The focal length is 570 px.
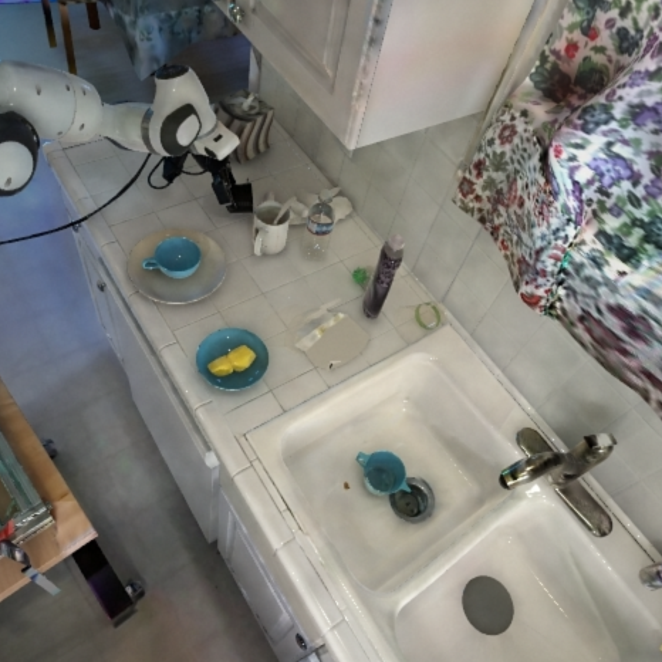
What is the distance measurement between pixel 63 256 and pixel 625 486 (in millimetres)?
2201

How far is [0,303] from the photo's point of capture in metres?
2.205

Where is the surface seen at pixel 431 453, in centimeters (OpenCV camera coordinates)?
(24.4, 29.8, 138.1)

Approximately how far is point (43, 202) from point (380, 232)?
5.831 ft

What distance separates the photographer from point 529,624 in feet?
3.960

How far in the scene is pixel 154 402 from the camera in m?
1.608

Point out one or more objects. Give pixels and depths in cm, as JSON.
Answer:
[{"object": "flat beige packaging", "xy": [331, 344], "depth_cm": 126.3}, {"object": "blue bowl", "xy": [208, 351], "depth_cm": 117.6}, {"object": "water bottle", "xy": [316, 252], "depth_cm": 135.4}, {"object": "white flowered mug", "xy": [264, 243], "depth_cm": 134.4}]

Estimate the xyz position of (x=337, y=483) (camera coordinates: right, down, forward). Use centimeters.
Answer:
(1.5, 34.7, 129.8)

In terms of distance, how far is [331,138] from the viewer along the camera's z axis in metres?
1.478

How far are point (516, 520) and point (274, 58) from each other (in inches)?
41.51

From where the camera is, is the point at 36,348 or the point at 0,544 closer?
the point at 0,544

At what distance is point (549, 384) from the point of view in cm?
118.0

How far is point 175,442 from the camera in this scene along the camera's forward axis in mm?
1560

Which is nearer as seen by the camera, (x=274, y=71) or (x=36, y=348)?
(x=274, y=71)

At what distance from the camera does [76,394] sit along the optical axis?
205.7cm

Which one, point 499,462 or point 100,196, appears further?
point 100,196

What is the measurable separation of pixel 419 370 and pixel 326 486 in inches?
13.52

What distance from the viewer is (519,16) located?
0.879 m
